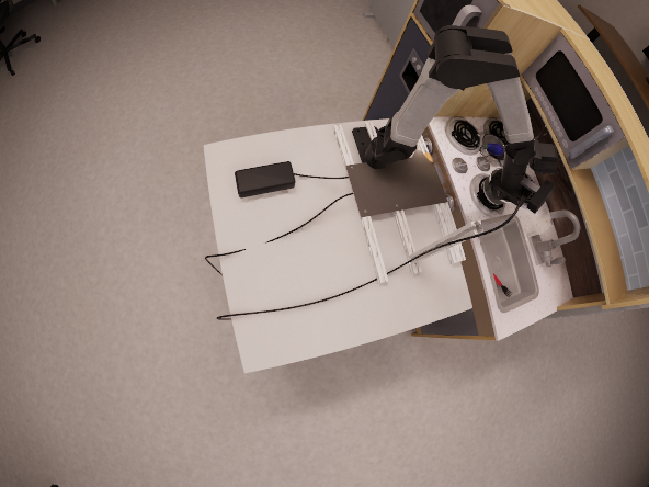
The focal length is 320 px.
1. camera-to-point (272, 404) minus camera-to-point (448, 74)?
77.5cm
2. Give me the range from the camera to the microwave near (575, 87).
55.0cm
3. Figure out whether point (332, 63) or point (379, 179) is nearer the camera.
Point (379, 179)
4. Can you tell how far point (469, 24) is from the camera?
59.2cm
5. In this picture, how far from the camera is point (75, 309)?
111.2cm
